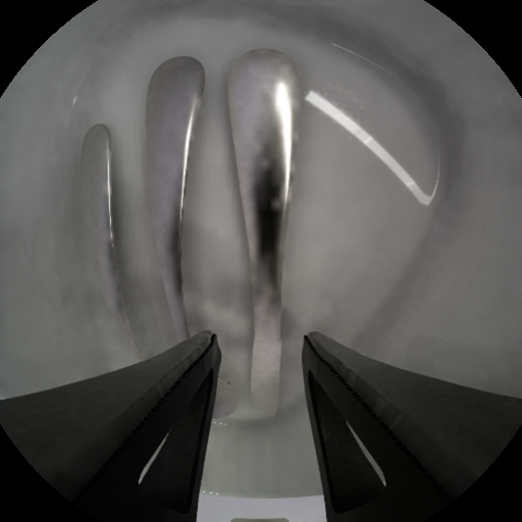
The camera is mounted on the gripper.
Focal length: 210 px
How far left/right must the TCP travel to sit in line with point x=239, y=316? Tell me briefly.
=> 0.9 cm left to line up with point x=239, y=316.
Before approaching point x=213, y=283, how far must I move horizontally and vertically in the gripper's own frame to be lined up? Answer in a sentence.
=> Shift 1.7 cm left and 2.1 cm up.
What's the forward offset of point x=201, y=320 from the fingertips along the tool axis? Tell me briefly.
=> Point x=201, y=320: 0.9 cm.
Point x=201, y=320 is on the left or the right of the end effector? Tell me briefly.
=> Easy: left.
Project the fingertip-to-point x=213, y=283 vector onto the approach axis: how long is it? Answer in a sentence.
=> That'd be 0.5 cm.
